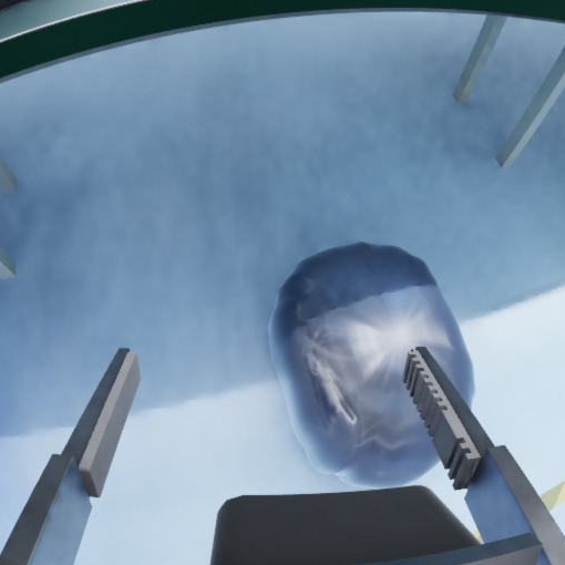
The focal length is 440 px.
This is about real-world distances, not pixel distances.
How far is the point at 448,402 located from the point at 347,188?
1034 millimetres

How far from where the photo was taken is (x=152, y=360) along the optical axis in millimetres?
891

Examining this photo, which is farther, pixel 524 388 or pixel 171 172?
pixel 171 172

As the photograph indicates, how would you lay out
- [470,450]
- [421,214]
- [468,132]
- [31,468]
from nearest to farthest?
1. [470,450]
2. [31,468]
3. [421,214]
4. [468,132]

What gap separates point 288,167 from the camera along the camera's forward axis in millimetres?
1121

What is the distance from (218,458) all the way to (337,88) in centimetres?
110.5

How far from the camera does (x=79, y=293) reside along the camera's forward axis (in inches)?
36.97

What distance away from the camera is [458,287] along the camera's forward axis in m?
1.013

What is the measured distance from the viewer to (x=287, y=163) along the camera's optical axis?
1127mm

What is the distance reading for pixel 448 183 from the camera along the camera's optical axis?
1.144 meters

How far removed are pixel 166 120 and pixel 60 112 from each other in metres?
0.368

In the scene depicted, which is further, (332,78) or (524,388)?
(332,78)

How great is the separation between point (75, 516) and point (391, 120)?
1323 mm

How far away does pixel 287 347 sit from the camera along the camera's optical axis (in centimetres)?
71.9

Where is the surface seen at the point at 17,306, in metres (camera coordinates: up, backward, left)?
(-0.058, -0.912, 0.637)

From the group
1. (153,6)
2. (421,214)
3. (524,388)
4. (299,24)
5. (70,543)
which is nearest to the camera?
(70,543)

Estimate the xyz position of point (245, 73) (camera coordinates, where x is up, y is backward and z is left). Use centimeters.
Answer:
(66.4, -127.2, 11.0)

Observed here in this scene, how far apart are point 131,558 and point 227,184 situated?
90.4cm

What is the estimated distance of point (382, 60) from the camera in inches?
53.30

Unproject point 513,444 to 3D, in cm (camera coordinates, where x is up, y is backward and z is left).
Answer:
(-37.0, -86.3, -53.8)

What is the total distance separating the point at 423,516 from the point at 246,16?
289 mm

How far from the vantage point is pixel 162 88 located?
1228mm
